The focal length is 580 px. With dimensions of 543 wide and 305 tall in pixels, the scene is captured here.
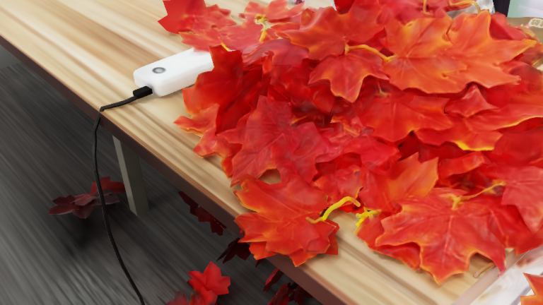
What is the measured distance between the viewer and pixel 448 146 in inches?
24.98

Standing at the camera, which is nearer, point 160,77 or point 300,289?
point 160,77

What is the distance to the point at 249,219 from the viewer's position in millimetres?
580

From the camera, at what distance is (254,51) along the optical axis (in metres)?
0.728

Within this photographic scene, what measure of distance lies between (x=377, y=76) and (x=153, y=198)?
4.326 feet

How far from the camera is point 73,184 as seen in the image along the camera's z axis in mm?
1947

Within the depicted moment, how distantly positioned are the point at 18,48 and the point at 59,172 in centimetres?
107.5

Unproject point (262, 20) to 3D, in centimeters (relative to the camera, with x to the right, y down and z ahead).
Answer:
(-1.6, -23.7, 105.4)

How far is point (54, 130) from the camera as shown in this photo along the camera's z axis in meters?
2.242

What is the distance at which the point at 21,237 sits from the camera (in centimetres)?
173.9

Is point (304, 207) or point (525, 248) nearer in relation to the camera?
point (525, 248)

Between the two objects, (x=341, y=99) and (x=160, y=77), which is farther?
(x=160, y=77)

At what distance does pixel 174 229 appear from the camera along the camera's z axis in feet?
5.692

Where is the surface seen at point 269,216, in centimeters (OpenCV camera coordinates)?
(-0.2, 6.5, 59.4)

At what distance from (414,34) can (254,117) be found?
215mm

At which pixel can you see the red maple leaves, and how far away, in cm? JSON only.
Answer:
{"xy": [216, 285], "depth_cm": 149.3}

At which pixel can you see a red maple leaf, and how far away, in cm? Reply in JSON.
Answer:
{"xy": [276, 142], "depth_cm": 66.5}

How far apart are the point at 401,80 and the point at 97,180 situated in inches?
17.30

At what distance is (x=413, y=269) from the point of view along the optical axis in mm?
530
